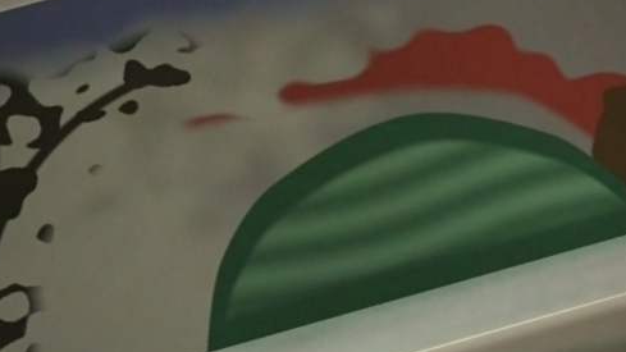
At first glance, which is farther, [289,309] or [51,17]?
[51,17]

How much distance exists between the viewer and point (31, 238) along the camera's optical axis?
52.2 cm

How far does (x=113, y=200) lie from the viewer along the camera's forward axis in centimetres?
52.6

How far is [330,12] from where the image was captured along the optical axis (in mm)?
547

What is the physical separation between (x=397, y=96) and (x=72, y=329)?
66 mm

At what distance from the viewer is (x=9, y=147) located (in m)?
0.533

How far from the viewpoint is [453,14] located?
0.545m

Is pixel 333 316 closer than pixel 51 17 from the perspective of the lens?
Yes

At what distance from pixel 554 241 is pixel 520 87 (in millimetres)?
31

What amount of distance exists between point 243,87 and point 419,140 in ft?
0.099

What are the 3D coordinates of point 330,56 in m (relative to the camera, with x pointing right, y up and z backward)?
(0.003, 0.019, -0.541)

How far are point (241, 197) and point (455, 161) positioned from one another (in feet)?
0.111

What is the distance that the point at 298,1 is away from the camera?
0.548 metres

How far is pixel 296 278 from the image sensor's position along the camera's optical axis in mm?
514

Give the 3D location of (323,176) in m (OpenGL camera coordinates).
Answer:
(0.002, 0.000, -0.526)

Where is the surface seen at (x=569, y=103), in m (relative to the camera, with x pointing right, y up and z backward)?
(0.040, 0.011, -0.532)

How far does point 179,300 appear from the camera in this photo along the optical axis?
1.683 ft

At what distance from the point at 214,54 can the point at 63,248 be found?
0.145ft

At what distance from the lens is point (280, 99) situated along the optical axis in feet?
1.759

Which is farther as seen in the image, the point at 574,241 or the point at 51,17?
the point at 51,17

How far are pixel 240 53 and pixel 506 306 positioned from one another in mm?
65
